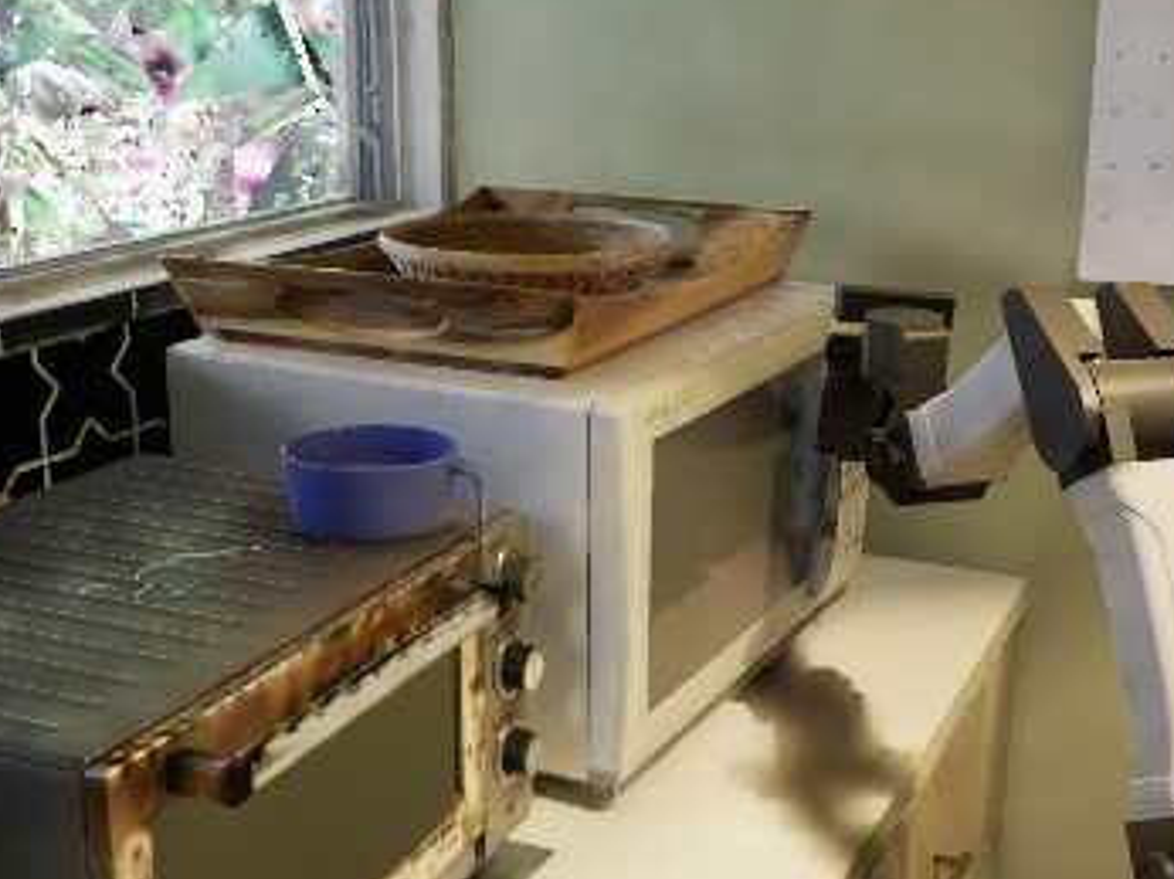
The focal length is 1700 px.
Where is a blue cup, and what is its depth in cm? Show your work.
Location: (330, 503)
Endpoints: (288, 491), (487, 474)
Size in pixels = sqrt((487 - 288)^2 + (491 - 474)^2) = 200 px
Real size ≈ 12.0 cm
Distance from the camera = focal length * real size / size in pixels = 1700 * 12.0 / 200 = 102.0 cm
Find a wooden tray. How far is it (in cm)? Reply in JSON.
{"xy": [327, 310], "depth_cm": 142.2}
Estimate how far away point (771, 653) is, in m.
1.500
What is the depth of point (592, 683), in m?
1.210
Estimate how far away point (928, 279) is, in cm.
168.4
